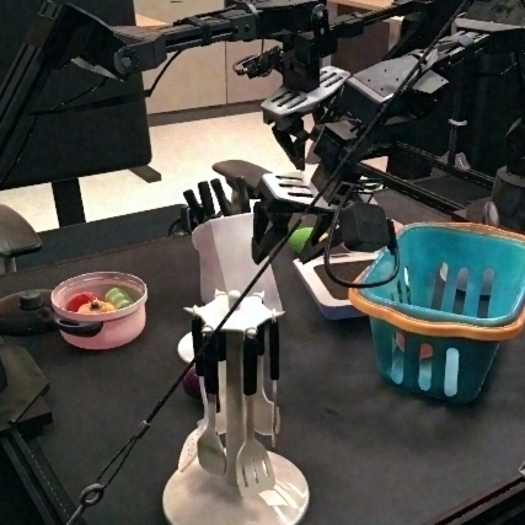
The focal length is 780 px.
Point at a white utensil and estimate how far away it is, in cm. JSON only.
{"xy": [273, 332], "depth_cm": 64.9}
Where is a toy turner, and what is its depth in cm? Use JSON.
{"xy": [251, 353], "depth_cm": 62.8}
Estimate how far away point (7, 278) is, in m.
1.130
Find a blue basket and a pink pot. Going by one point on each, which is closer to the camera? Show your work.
Blue basket: pixel (419, 244), depth ≈ 102.4 cm
Pink pot: pixel (85, 326), depth ≈ 92.3 cm
Comparison: 92.3 < 102.4
Closer to the camera: pink pot
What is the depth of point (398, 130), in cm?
171.8
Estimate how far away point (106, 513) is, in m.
0.716
